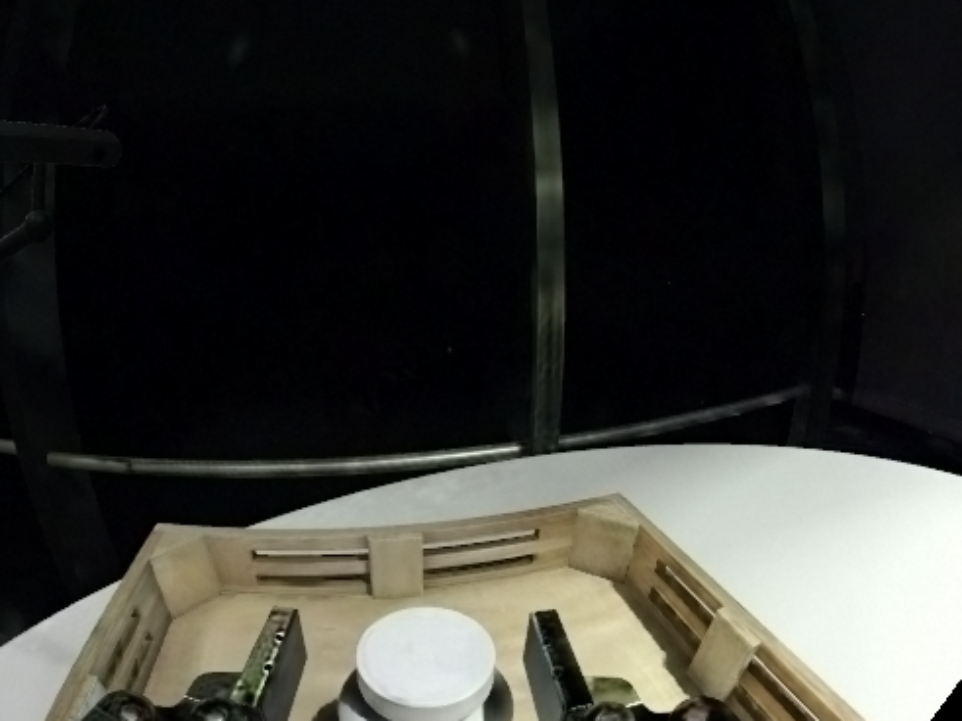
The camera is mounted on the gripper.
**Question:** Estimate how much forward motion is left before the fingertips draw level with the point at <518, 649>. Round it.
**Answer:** ~3 inches

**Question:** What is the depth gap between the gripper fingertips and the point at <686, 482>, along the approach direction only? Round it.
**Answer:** ~9 inches

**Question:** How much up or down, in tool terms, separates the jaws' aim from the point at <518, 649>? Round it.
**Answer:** down by 4 inches

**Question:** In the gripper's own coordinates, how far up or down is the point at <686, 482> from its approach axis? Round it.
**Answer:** down by 3 inches

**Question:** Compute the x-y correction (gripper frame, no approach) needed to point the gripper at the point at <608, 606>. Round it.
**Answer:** right by 5 inches, then down by 4 inches

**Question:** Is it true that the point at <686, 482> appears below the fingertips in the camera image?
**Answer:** no

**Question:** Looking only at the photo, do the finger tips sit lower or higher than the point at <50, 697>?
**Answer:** higher

